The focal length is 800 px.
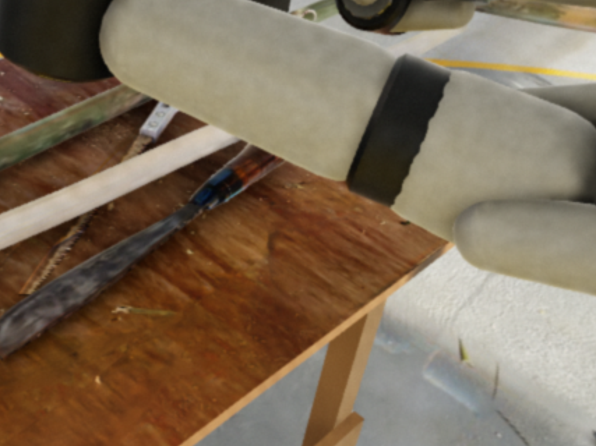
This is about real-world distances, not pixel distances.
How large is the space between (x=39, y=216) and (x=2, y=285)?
61 millimetres

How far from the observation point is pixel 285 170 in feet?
2.512

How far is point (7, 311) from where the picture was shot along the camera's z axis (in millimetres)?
557

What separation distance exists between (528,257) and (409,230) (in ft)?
1.361

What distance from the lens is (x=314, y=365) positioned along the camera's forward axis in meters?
1.516

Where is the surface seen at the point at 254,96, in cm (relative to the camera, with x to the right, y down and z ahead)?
(-1.8, -5.2, 32.9)

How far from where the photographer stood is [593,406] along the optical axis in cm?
155.5

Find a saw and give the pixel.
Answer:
(84,220)

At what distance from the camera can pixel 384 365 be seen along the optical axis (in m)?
1.547

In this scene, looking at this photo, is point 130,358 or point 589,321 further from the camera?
point 589,321

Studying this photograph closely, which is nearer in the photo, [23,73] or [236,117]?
[236,117]

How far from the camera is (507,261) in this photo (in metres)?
0.311

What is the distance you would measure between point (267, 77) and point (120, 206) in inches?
15.05

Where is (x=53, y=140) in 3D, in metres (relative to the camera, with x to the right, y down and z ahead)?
(-0.222, -0.076, 0.716)

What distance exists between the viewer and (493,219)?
1.024ft

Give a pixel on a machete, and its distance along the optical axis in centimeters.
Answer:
[53,307], 56.3 centimeters

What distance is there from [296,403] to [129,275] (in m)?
0.880

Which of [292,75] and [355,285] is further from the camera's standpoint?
[355,285]

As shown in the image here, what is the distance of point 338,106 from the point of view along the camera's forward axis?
1.059 ft
